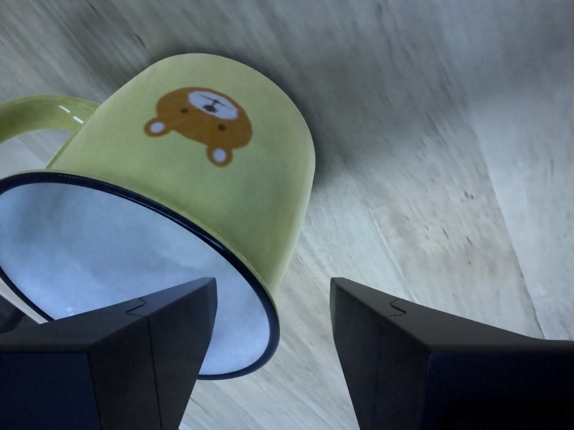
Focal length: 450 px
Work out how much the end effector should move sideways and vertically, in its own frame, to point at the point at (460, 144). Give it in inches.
To line the gripper up with the point at (460, 144) in its own frame, it should move 2.8 in to the right and 1.4 in up.
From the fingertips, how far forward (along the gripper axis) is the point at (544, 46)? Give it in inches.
Still 1.0 in.
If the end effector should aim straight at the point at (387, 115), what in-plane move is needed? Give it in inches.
1.7 in to the right and 1.8 in up, then it's aligned.
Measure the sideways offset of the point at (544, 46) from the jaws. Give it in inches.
Estimate: 3.3 in to the right.
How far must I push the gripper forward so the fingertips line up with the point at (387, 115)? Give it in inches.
Close to 1.9 in.
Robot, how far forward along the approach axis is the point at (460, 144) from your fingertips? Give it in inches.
1.8 in more.
